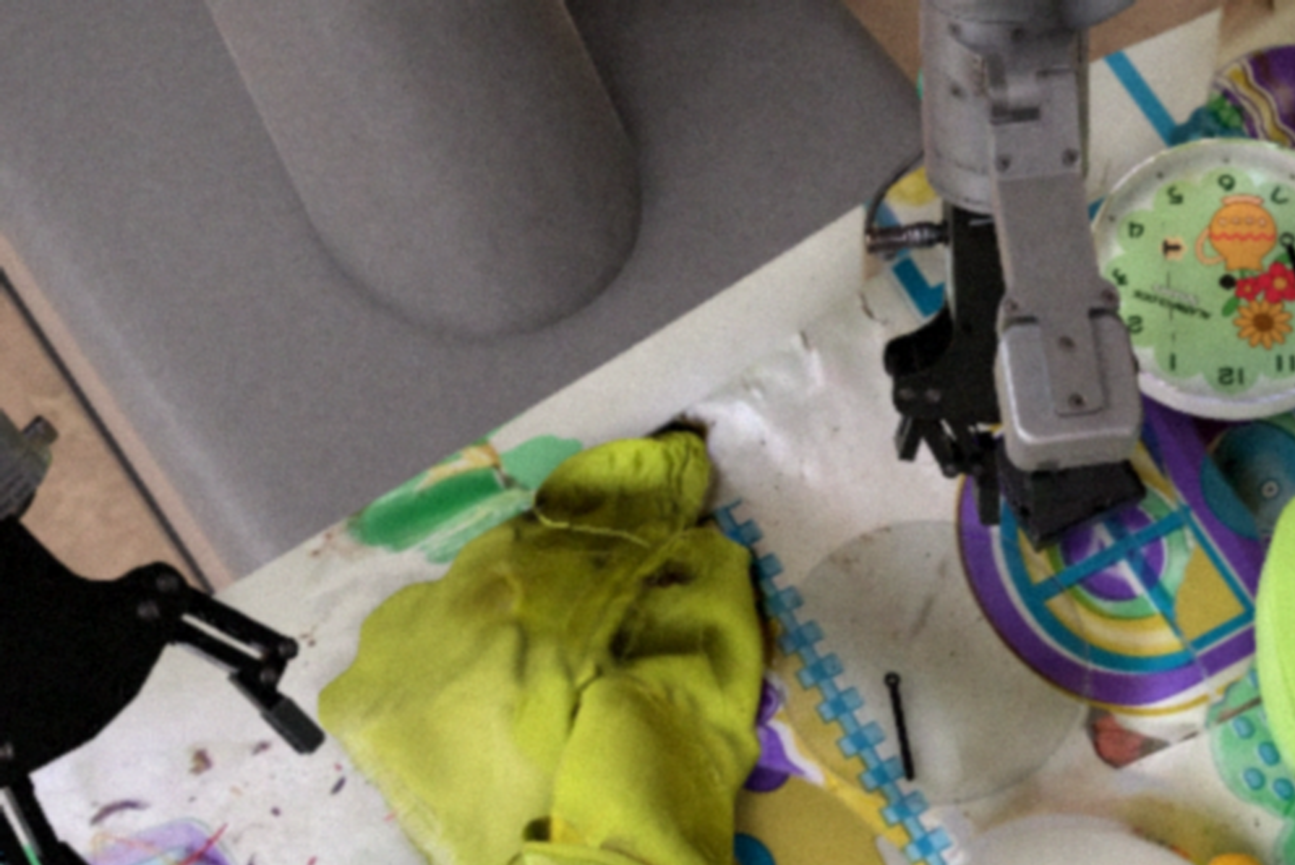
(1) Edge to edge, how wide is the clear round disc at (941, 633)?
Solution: 0.122 m wide.
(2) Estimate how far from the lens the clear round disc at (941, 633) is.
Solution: Estimated at 1.173 m.
